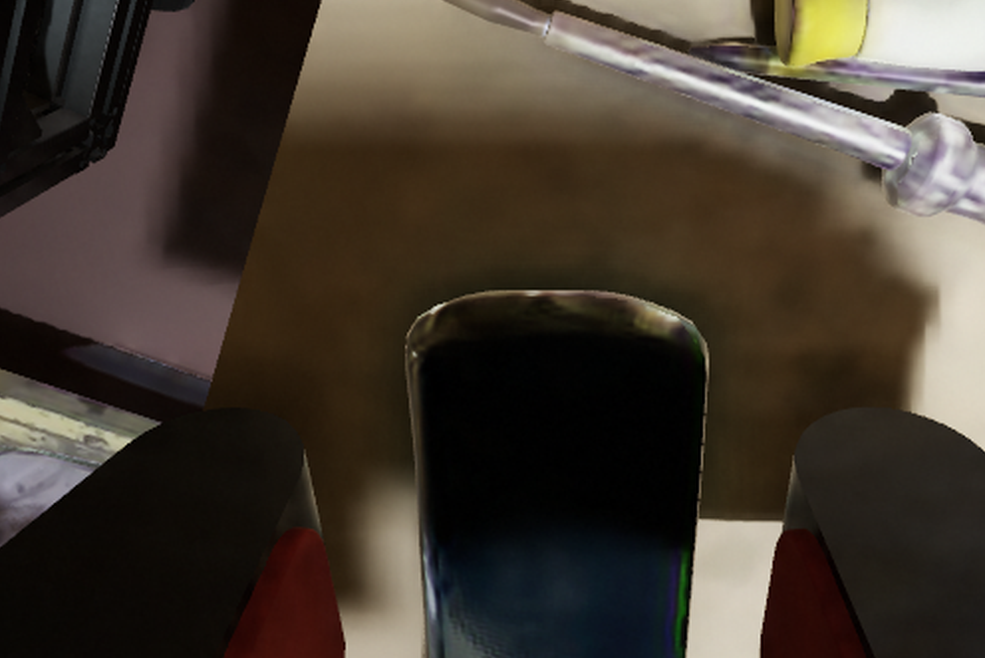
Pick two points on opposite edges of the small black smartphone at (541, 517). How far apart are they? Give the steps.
True size ≈ 4.4 cm
Edges: (417, 517), (699, 517)
Size in the image = 699 - 417 = 282 px
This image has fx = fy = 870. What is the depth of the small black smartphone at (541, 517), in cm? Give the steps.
Distance from the camera = focal length × true size / size in the image = 870 × 4.4 / 282 = 13.6 cm
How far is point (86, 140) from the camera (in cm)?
55.7
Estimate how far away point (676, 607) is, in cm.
14.3
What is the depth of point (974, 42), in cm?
10.2
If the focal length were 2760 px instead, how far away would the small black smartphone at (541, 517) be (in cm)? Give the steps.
Distance from the camera = focal length × true size / size in the image = 2760 × 4.4 / 282 = 43.1 cm
